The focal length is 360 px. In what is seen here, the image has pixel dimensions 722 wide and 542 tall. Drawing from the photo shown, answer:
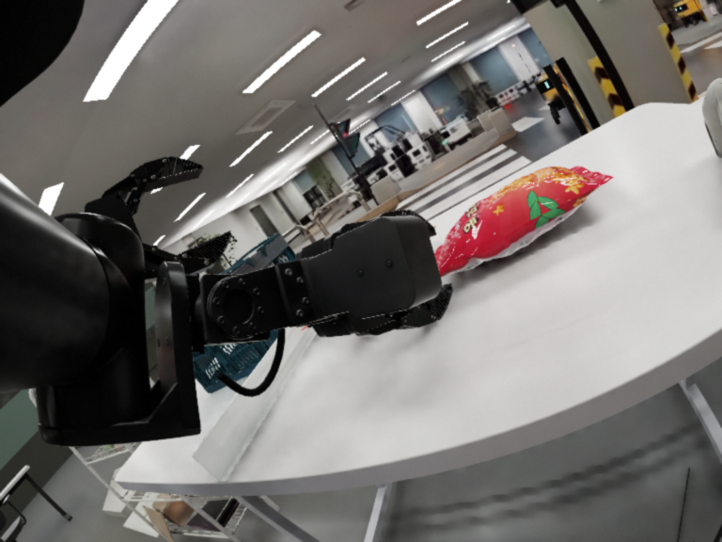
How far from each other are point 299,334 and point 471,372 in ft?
1.10

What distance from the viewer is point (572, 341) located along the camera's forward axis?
0.21 metres

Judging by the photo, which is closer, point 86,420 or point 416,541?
point 86,420

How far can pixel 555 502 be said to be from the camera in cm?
69.4

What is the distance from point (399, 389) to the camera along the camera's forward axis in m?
0.30

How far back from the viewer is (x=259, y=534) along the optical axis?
1.18 meters

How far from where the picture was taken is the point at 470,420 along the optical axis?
0.713ft

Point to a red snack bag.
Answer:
(484, 233)

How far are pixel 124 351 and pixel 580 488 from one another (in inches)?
39.90

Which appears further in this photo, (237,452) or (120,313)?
(237,452)

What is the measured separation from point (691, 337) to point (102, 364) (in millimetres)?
321

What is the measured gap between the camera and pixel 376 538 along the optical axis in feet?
2.81

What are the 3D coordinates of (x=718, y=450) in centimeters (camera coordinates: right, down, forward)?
(78.4, 39.2, 42.0)

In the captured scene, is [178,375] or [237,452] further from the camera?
[237,452]

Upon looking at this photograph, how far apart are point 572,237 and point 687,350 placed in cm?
20.7

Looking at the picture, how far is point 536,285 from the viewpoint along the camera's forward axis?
0.30 m

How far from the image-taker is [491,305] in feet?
1.07

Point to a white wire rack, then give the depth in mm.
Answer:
(139, 515), 1222 mm

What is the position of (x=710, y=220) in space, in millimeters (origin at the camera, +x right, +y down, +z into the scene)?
(287, -41, 190)
